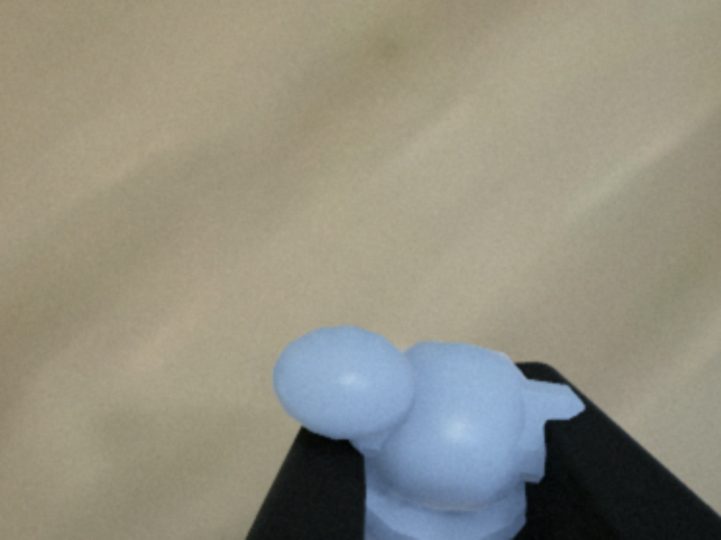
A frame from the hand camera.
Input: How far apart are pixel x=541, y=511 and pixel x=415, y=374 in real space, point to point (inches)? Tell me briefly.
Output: approx 0.5 inches
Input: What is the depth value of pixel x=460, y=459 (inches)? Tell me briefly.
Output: That's 2.6 inches.
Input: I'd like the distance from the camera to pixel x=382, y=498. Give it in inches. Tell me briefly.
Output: Around 2.9 inches.
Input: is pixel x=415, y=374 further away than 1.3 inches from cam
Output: yep
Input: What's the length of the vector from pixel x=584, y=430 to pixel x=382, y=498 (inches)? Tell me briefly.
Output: Close to 0.6 inches.
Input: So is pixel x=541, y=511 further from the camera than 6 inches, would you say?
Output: nope
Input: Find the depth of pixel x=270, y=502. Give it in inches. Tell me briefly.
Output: Approximately 2.4 inches.
